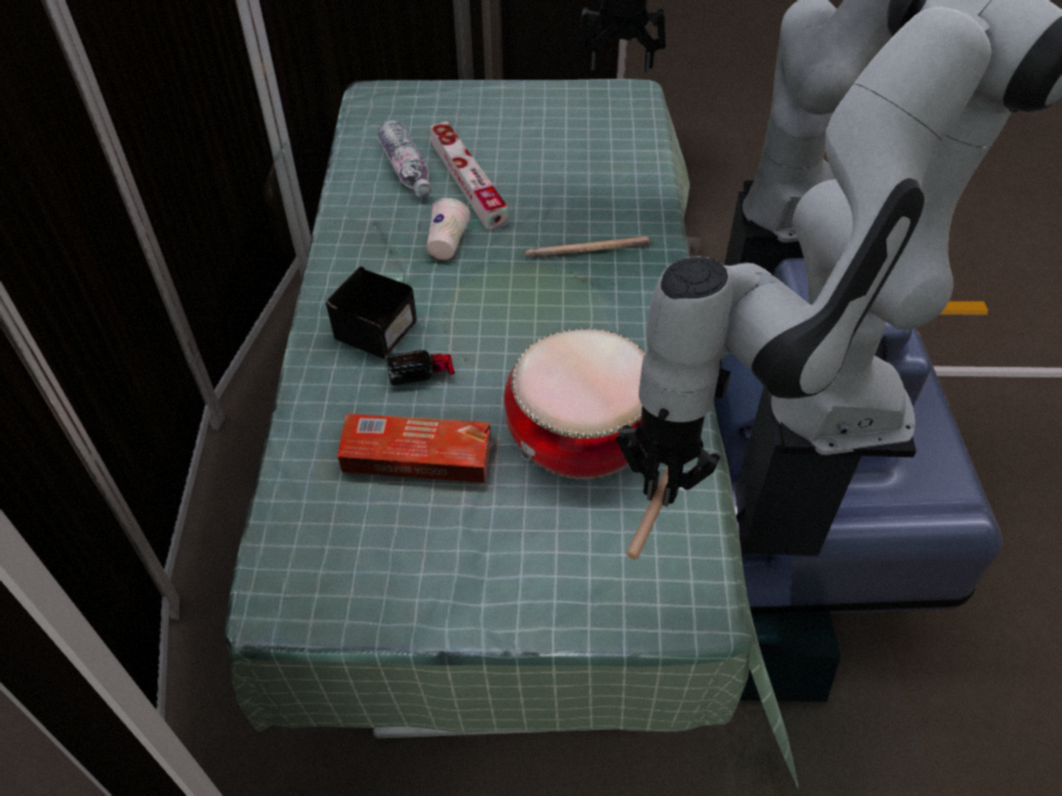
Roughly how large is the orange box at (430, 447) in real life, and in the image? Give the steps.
Physical size ≈ 23.1 cm
Edge pixels: (340, 441), (489, 452)
Size in pixels = √((489 - 340)² + (452 - 441)²) = 149 px
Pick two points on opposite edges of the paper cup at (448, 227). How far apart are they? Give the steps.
Physical size ≈ 11.3 cm
Edge pixels: (445, 258), (452, 199)
Size in pixels = √((452 - 445)² + (258 - 199)²) = 59 px
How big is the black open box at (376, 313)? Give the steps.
Physical size ≈ 14.7 cm
Edge pixels: (331, 295), (410, 327)
Size in pixels = √((410 - 331)² + (327 - 295)²) = 85 px
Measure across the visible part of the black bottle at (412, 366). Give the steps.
Physical size ≈ 7.2 cm
Edge pixels: (388, 371), (431, 364)
Size in pixels = √((431 - 388)² + (371 - 364)²) = 44 px
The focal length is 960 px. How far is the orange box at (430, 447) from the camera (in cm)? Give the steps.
Distance = focal length · physical size / size in pixels = 960 · 23.1 / 149 = 148.8 cm
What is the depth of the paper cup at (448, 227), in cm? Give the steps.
Distance = focal length · physical size / size in pixels = 960 · 11.3 / 59 = 183.9 cm
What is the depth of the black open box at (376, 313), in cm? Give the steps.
Distance = focal length · physical size / size in pixels = 960 · 14.7 / 85 = 166.0 cm
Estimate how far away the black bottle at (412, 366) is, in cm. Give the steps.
Distance = focal length · physical size / size in pixels = 960 · 7.2 / 44 = 157.1 cm
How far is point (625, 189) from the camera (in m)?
1.94
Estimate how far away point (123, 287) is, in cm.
192.0
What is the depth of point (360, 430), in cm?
149.4
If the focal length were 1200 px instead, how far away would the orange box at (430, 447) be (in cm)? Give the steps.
Distance = focal length · physical size / size in pixels = 1200 · 23.1 / 149 = 186.0 cm
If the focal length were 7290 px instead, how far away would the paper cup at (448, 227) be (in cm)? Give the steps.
Distance = focal length · physical size / size in pixels = 7290 · 11.3 / 59 = 1396.2 cm
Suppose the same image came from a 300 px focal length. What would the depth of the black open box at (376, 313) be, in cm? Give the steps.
Distance = focal length · physical size / size in pixels = 300 · 14.7 / 85 = 51.9 cm
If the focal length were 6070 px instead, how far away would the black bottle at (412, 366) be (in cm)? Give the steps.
Distance = focal length · physical size / size in pixels = 6070 · 7.2 / 44 = 993.3 cm
